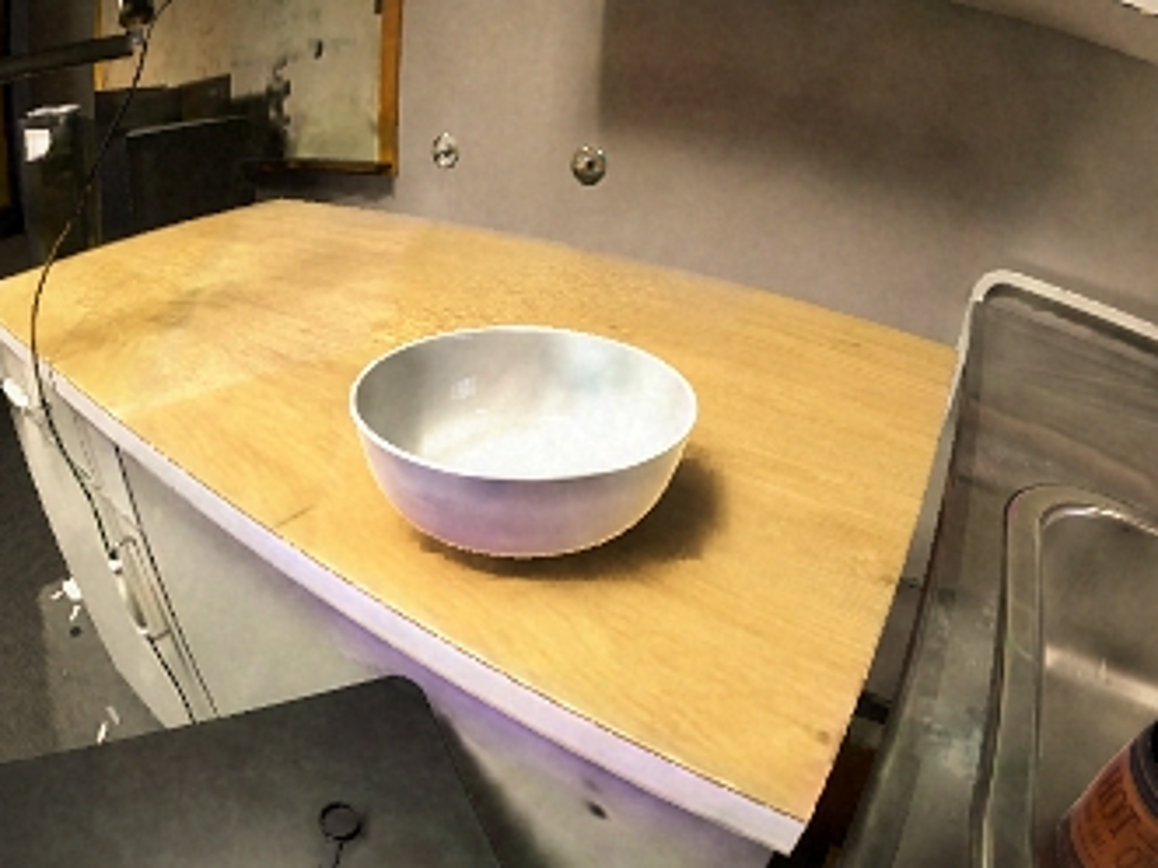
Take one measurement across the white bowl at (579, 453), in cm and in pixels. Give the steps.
Actual size ≈ 14.5 cm
Edge pixels: (361, 441), (684, 441)
Apparent size = 684 - 361 = 323 px
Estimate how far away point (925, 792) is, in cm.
23.9
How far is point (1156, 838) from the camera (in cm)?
27.6
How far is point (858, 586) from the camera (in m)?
0.34
